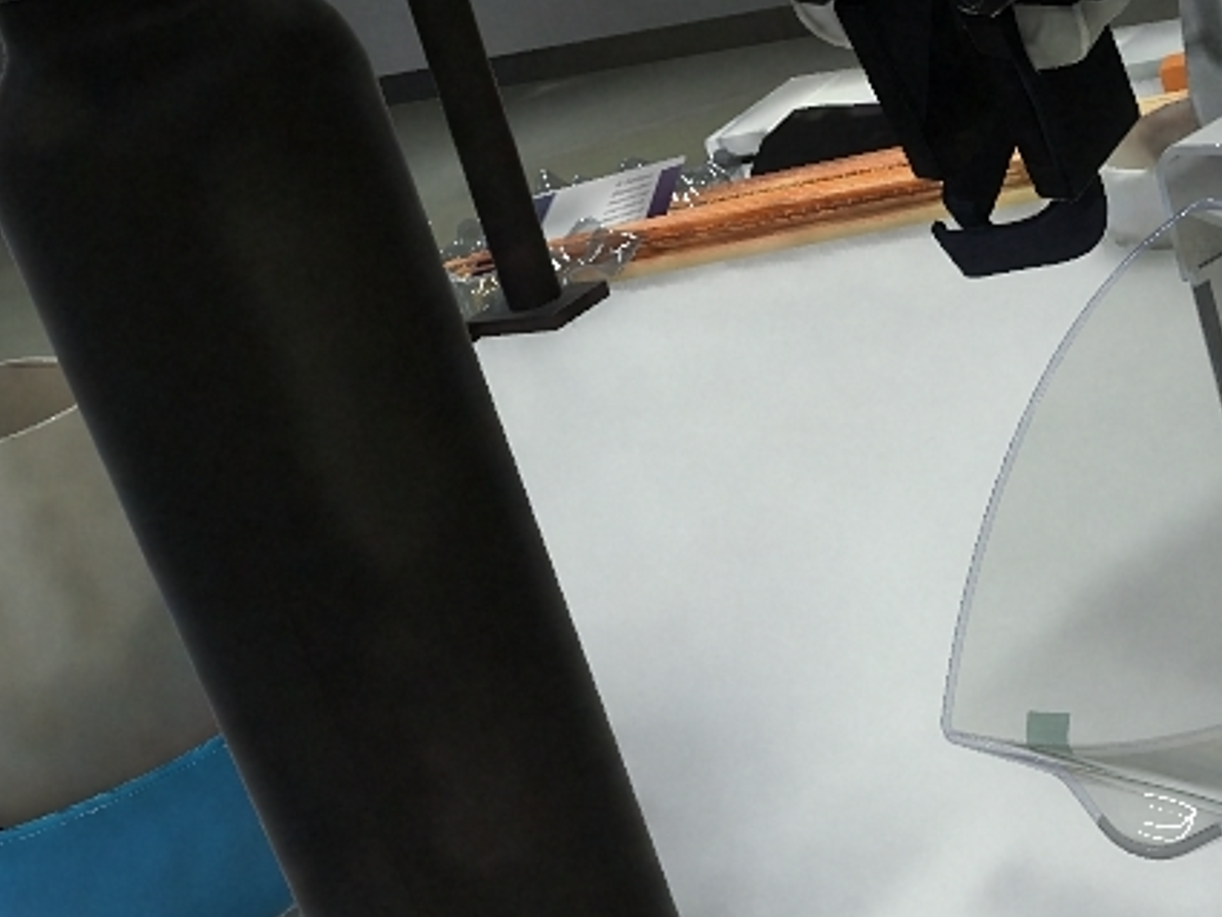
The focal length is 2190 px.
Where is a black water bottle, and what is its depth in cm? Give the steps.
Location: (303, 271)
Edge pixels: (170, 612), (523, 480)
Apparent size = √((523 − 170)² + (612 − 480)²) = 377 px
True size ≈ 7.0 cm
Depth = focal length × true size ÷ apparent size = 2190 × 7.0 ÷ 377 = 40.7 cm
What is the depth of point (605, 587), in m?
0.68
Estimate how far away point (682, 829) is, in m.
0.54
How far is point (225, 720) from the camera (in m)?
0.42
